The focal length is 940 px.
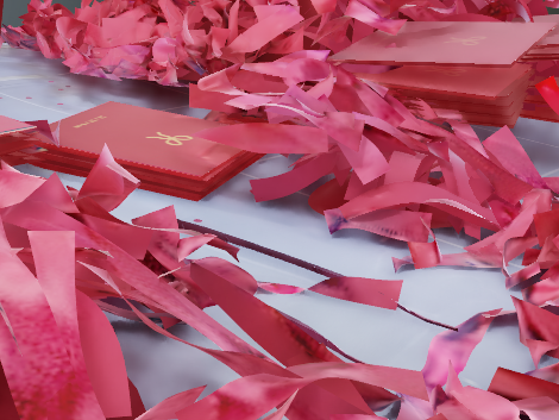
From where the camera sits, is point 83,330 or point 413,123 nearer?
point 83,330

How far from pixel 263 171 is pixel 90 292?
0.332 m

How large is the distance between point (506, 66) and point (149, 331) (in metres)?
0.361

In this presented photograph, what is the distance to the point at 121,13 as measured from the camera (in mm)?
917

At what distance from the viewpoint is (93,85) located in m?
0.922

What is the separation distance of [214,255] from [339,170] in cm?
15.3

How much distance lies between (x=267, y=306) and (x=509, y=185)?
1.005 feet

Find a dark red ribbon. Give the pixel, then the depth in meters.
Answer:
(245,244), 0.558 meters

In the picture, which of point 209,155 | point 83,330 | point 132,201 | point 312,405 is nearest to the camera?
point 312,405

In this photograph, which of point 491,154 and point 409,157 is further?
point 491,154

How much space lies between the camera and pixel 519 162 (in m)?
0.688

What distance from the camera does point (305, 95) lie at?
0.623 m

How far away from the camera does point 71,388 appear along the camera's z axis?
0.305 metres

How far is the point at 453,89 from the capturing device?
0.704 meters

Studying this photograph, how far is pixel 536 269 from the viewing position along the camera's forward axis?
1.798 ft

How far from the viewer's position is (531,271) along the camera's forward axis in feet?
1.803

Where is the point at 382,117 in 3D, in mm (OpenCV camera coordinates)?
(70, -63, 644)

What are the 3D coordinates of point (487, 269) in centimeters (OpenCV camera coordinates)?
(12.4, 3.6, 57.4)
